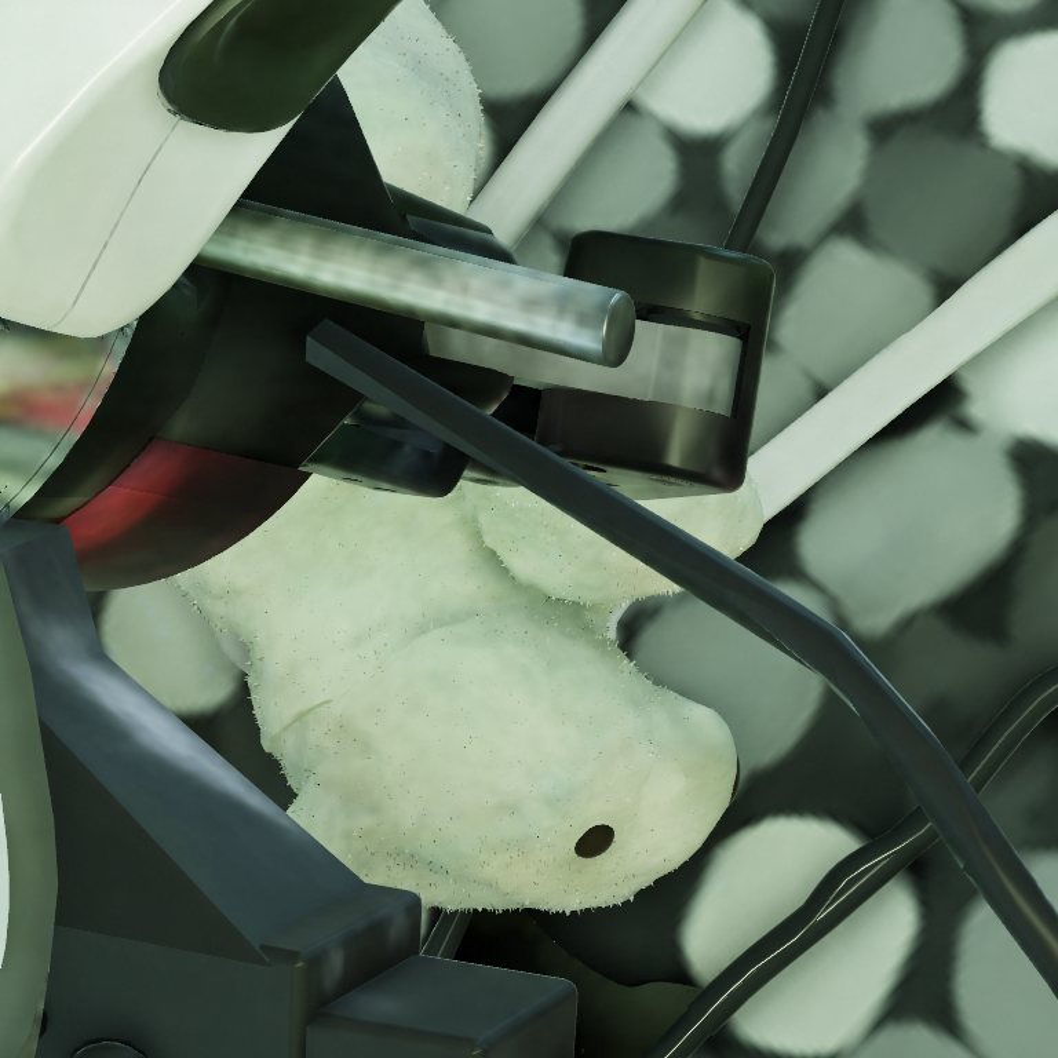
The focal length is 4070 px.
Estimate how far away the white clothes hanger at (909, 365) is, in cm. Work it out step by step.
Physical size ≈ 1.2 cm
Edge pixels: (891, 342), (929, 390)
Size in pixels = √((929 − 891)² + (390 − 342)²) = 61 px
Depth = focal length × physical size ÷ size in pixels = 4070 × 1.2 ÷ 61 = 80.1 cm
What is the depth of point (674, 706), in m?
0.708
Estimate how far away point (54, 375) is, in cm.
38.5
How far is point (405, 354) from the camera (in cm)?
45.2
